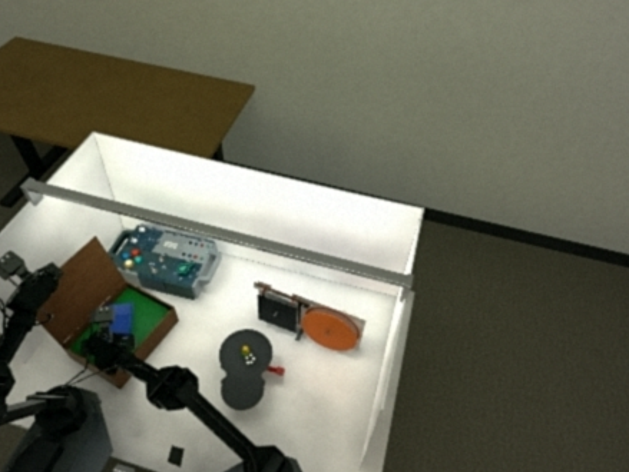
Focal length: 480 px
What's the camera depth reading for the figure-eight board at column 251, row 382?
A: 1.43 metres
B: 0.84 metres
C: 2.43 metres
A
Distance of the square plate at column 265, row 306 from the lens?
A: 3.36 metres
B: 0.73 metres
C: 0.34 metres
D: 1.57 metres
D
Is the control box at column 168, row 275 more than 0.7 metres from where the picture was taken?
A: Yes
B: No
A
Given the round plate at column 324, row 322 and point column 65, row 421, return the one closer to the camera.
A: point column 65, row 421
B: the round plate at column 324, row 322
A
What is the true 3D distance from the figure-eight board at column 251, row 382 to the round plate at column 324, row 322?
A: 0.50 metres
B: 0.86 metres
C: 0.29 metres
C
Distance from the control box at column 168, row 275 to the square plate at column 265, row 306?
A: 0.38 metres
B: 0.05 metres
C: 0.09 metres
D: 0.19 metres
A
Seen from the camera, which is farther off, point column 350, row 396 or point column 40, row 446?
A: point column 40, row 446
B: point column 350, row 396
B
i need the depth for point column 68, row 219
A: 2.37 metres
B: 1.55 metres
B
